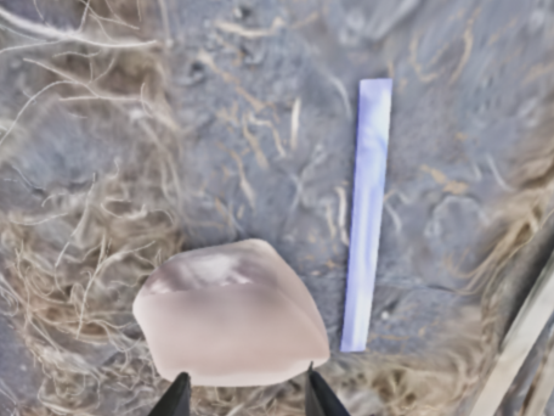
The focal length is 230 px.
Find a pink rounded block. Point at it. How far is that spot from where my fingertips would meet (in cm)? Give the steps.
Where the fingertips would meet: pixel (248, 382), depth ~ 9.1 cm
Pink rounded block: pixel (221, 335), depth ~ 19.2 cm
Ahead = object depth - fingertip depth = 19.2 - 9.1 = 10.1 cm
Right of the fingertips ~ -2.2 cm
Down from the fingertips ~ 2.3 cm
Total distance = sqrt(ahead**2 + right**2 + down**2) = sqrt(10.1**2 + (-2.2)**2 + 2.3**2) = 10.6 cm
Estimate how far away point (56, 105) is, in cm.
21.0
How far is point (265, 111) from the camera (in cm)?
20.5
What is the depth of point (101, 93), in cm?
20.5
